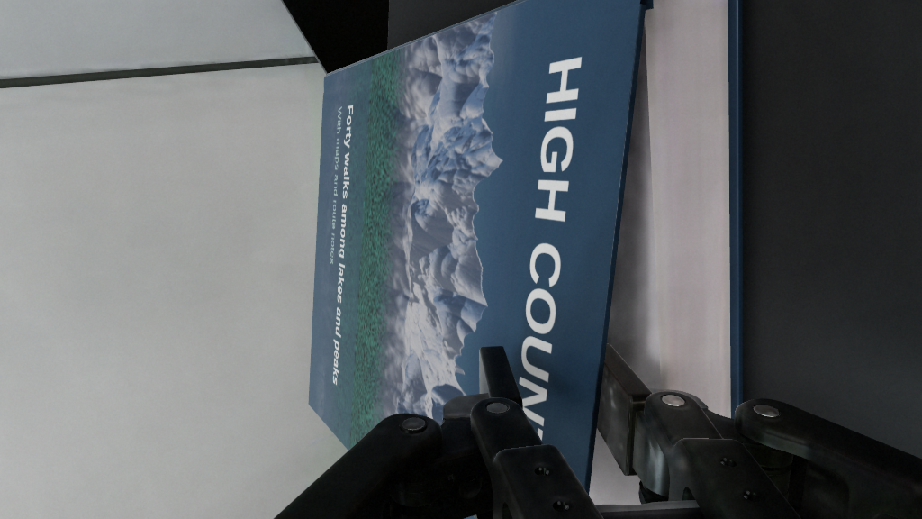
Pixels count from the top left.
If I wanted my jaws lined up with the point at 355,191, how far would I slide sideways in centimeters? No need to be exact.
left by 7 cm
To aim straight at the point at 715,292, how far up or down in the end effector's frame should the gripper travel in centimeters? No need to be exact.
up by 2 cm
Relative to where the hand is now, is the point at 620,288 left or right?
right
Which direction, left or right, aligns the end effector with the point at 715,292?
right
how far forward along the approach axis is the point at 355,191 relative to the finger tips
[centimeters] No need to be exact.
14 cm
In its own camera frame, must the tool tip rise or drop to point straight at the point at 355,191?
up
